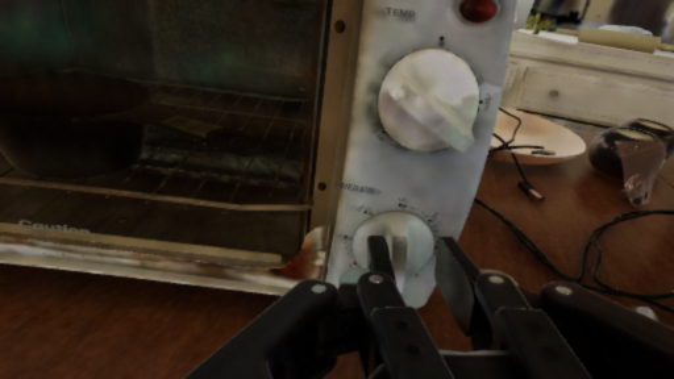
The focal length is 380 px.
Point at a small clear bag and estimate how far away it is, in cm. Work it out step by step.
Position in the image: (637, 184)
Opposite edges: (641, 141), (641, 203)
Size in the image = 203 - 141 = 62 px
Actual size: about 6.9 cm
Distance from the camera = focal length * actual size / size in the image = 380 * 6.9 / 62 = 42.3 cm
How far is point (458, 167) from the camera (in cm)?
17.0
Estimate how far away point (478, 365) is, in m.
0.09
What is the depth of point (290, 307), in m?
0.10
